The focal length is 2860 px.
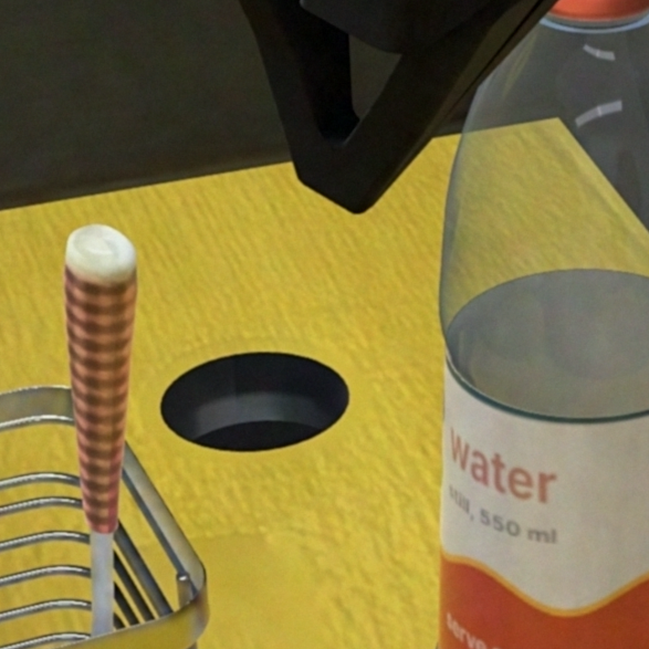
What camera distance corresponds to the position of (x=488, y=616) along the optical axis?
64.8 centimetres

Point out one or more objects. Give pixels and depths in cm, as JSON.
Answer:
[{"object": "clear plastic bottle", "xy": [630, 279], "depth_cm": 59.6}]

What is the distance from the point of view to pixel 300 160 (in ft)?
1.674

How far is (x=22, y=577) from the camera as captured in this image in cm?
69.5

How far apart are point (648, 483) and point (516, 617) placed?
4.6 cm

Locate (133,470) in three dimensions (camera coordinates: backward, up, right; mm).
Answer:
(-648, -33, -43)

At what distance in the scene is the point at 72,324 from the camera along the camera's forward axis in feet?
1.801

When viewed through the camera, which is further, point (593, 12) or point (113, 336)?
point (593, 12)

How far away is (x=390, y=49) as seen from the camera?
422 mm

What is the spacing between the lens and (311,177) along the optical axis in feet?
1.678

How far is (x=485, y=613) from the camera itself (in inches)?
25.51

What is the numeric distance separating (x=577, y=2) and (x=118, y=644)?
161 mm

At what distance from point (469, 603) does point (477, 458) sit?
0.131 feet

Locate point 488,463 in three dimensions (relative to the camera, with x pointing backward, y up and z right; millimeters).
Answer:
(-628, -31, 36)

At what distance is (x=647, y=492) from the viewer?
0.625 meters
